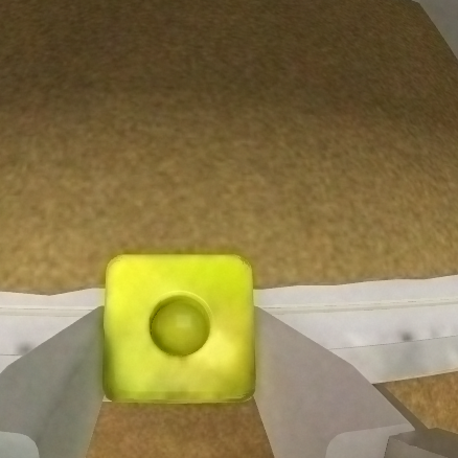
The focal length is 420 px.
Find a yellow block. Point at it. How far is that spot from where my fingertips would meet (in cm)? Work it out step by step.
Where the fingertips would meet: pixel (178, 334), depth: about 11.1 cm
Yellow block: pixel (206, 301), depth: about 9.2 cm
Ahead = object depth - fingertip depth = 9.2 - 11.1 = -1.9 cm
Right of the fingertips: about 0.6 cm
Down from the fingertips: about -1.1 cm
Total distance = sqrt(ahead^2 + right^2 + down^2) = sqrt((-1.9)^2 + 0.6^2 + (-1.1)^2) = 2.3 cm
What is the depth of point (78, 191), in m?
0.206
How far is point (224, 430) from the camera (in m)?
0.394
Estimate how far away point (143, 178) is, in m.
0.213
